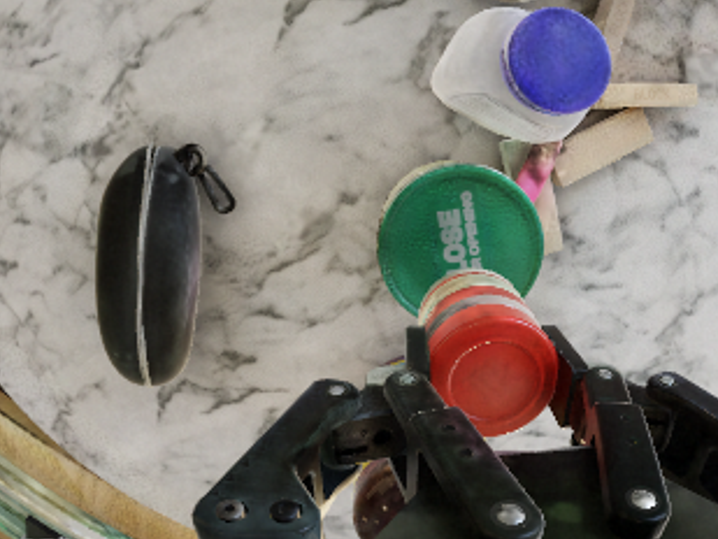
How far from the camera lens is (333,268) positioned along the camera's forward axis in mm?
311

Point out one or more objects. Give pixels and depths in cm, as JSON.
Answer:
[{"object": "small container", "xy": [493, 291], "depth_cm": 15.7}, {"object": "black oval case", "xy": [152, 270], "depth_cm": 24.3}]

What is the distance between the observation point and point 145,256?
0.789 feet

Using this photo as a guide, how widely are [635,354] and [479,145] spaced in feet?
0.659

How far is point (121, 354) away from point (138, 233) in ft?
0.250

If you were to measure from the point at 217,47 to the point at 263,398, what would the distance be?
0.250 m

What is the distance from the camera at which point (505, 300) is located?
150mm

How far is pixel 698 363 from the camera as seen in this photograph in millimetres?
315

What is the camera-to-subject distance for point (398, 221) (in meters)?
0.231

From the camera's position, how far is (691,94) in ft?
0.780

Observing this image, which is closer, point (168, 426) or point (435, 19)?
point (435, 19)

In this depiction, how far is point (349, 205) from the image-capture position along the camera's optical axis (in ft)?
0.979

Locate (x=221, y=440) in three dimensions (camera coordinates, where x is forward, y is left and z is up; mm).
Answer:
(355, 113, -137)

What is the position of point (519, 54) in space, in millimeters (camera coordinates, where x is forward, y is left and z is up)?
(144, -53, 74)

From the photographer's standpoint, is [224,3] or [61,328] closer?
[224,3]

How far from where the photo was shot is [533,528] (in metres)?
0.063

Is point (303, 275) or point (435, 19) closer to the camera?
point (435, 19)

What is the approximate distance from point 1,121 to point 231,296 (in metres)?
0.244
